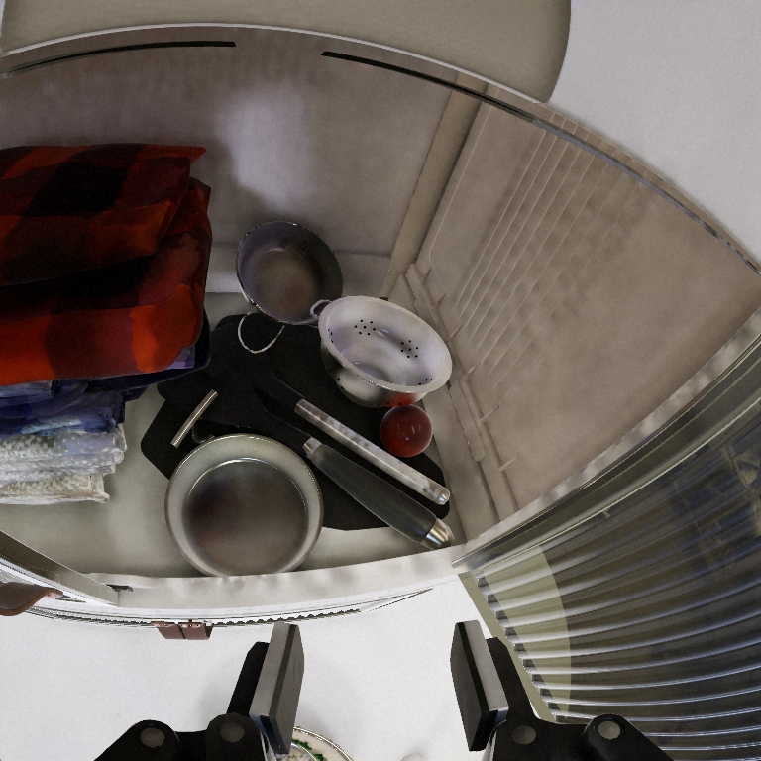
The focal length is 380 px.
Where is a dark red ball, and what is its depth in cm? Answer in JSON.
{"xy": [405, 441], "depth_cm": 25.5}
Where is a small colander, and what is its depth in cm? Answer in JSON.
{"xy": [402, 360], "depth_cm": 30.9}
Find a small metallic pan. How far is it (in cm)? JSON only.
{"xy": [223, 496], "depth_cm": 22.3}
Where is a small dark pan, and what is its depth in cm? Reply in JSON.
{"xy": [271, 264], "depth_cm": 28.8}
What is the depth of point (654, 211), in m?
0.125
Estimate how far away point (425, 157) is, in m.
0.276
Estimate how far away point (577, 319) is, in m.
0.176
